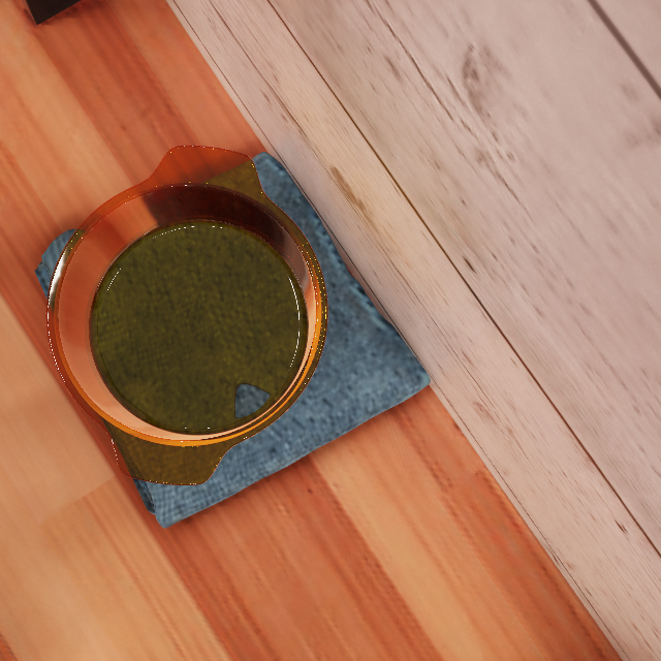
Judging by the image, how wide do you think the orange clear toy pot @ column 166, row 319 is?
~8.4 cm

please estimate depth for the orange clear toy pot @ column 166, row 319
~30.3 cm

